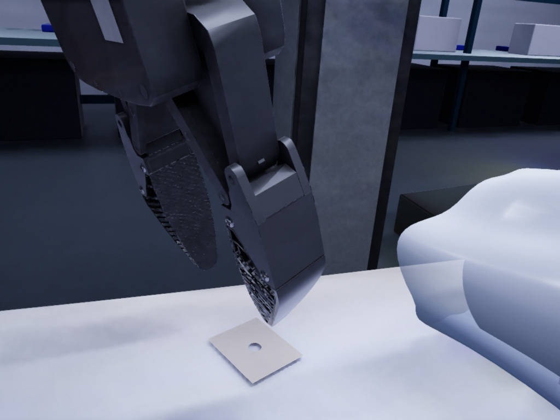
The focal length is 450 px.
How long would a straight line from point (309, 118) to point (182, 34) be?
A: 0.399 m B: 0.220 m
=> A
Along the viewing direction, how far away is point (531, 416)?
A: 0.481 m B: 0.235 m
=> B
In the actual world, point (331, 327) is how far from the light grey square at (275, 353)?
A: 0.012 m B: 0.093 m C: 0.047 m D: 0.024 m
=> C
